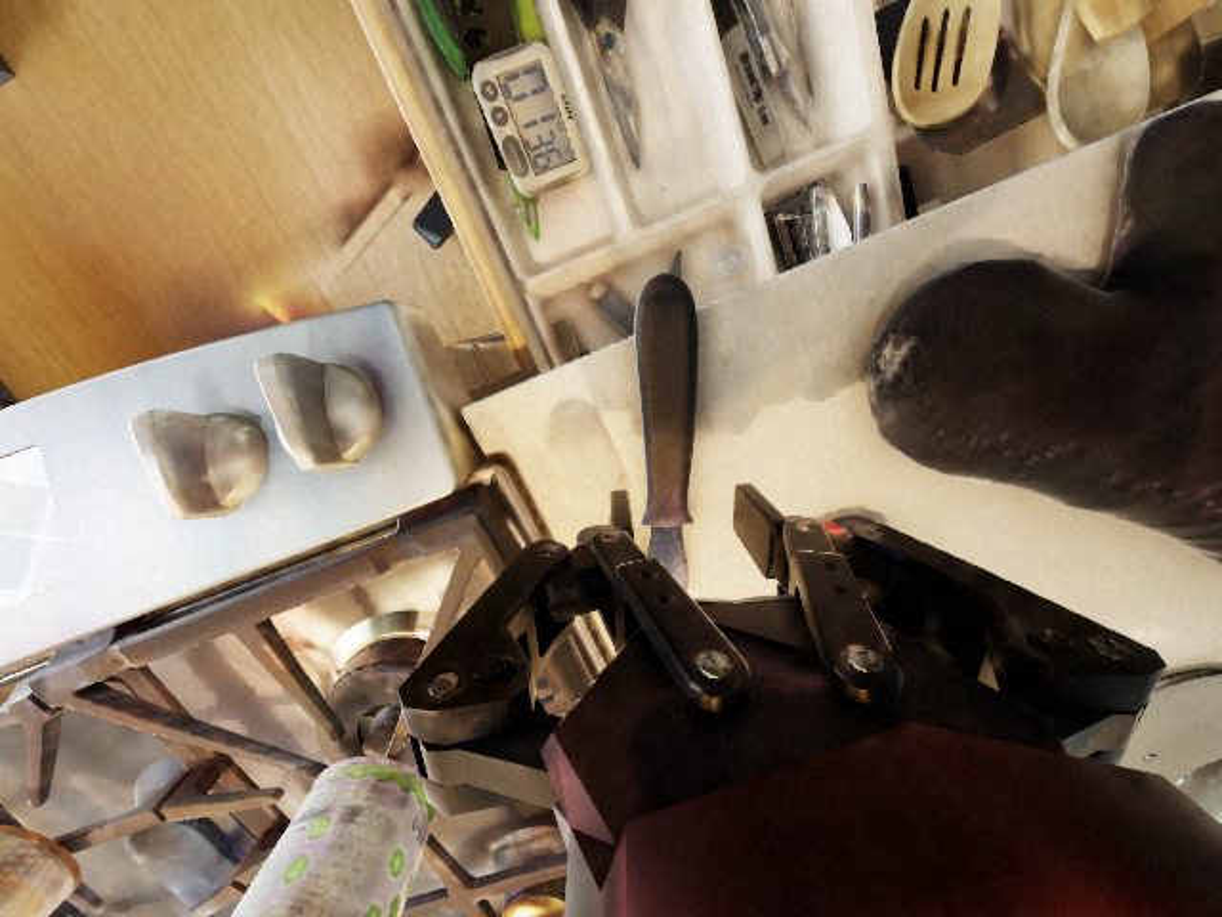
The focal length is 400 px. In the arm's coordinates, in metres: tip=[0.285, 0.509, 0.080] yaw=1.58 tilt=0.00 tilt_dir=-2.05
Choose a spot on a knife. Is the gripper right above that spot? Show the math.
Knife: pixel (665, 350)
Spot straight below the gripper: (662, 469)
Offset right in the image ≈ 0.002 m
Offset up in the image ≈ 0.063 m
Image right, in the arm's axes = (cos(yaw), sin(yaw)) = (cos(1.58), sin(1.58)) = (-0.009, 1.000)
Image up, in the arm's axes = (-sin(yaw), cos(yaw)) = (-1.000, -0.009)
Move = offset right × image right + offset up × image up = 0.002 × (-0.009, 1.000) + 0.063 × (-1.000, -0.009) = (-0.063, 0.001) m
Goal = tip + move = (0.285, 0.509) + (-0.063, 0.001) = (0.222, 0.510) m
Length of the move = √((-0.063)² + 0.001²) = 0.063 m
Lined up (within 0.02 m)? 0.063 ≥ 0.02, so no
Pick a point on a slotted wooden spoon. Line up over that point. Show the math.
Slotted wooden spoon: pixel (944, 107)
Spot straight below the gripper: (662, 469)
Offset right in the image ≈ 0.202 m
Offset up in the image ≈ 0.205 m
Image right, in the arm's axes = (cos(yaw), sin(yaw)) = (cos(1.58), sin(1.58)) = (-0.009, 1.000)
Image up, in the arm's axes = (-sin(yaw), cos(yaw)) = (-1.000, -0.009)
Move = offset right × image right + offset up × image up = 0.202 × (-0.009, 1.000) + 0.205 × (-1.000, -0.009) = (-0.207, 0.200) m
Goal = tip + move = (0.285, 0.509) + (-0.207, 0.200) = (0.078, 0.709) m
Length of the move = √((-0.207)² + 0.200²) = 0.288 m
Lined up already (within 0.02 m)? 0.288 ≥ 0.02, so no
